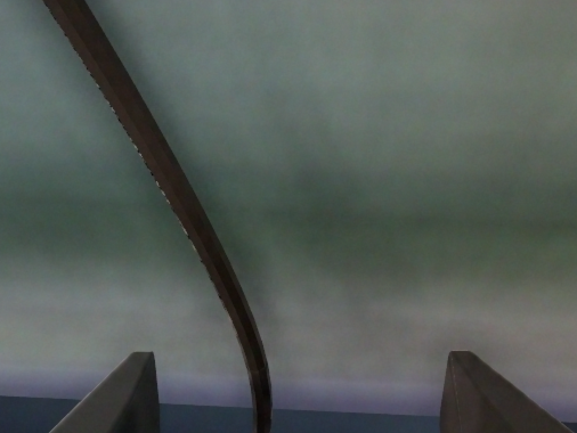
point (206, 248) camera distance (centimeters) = 8.7
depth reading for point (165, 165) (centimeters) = 7.7
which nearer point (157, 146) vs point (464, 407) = point (157, 146)
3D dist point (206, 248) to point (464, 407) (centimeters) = 4.1
